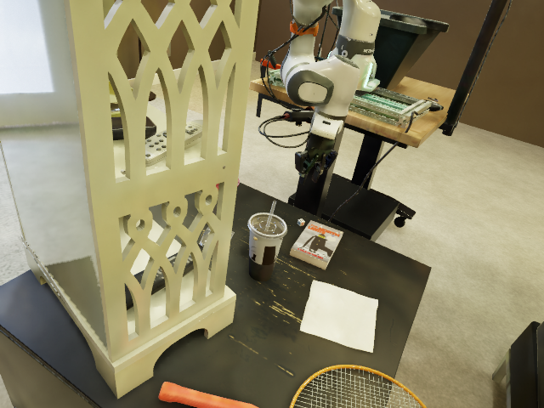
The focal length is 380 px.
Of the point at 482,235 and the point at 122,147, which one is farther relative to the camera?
the point at 482,235

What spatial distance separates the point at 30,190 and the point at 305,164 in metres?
0.675

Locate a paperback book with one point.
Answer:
(318, 243)

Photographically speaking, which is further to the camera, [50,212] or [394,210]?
[394,210]

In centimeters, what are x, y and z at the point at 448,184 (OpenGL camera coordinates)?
(117.1, 12.7, -254.2)

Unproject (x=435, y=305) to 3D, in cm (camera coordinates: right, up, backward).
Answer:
(66.9, -41.5, -156.4)

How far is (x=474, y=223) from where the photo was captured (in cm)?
216.5

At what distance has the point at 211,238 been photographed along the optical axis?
658 millimetres

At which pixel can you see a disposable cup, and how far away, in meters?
[265, 261], 0.909 meters

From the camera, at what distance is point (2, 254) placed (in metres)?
1.410

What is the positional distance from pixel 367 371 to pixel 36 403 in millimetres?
735

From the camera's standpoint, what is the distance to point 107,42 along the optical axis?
37.7 cm

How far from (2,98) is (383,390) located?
2.787 ft

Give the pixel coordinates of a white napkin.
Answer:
(346,308)

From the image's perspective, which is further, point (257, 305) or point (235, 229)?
point (235, 229)

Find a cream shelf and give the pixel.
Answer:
[81, 218]

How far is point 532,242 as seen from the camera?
209.8 cm

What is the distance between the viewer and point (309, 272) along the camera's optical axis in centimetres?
101.1

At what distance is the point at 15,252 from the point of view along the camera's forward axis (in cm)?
142.7

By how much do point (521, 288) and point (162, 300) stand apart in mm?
1699

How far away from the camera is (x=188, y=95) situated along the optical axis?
0.477 metres
